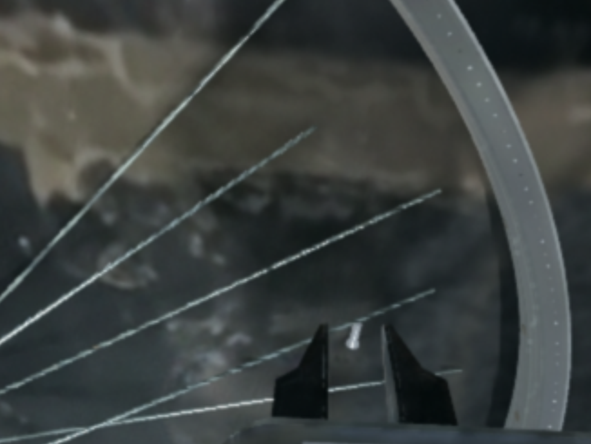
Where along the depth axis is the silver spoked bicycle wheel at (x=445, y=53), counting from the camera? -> 6.0 in
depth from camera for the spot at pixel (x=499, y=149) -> 6.6 in
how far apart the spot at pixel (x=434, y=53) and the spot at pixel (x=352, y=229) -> 4.0 in
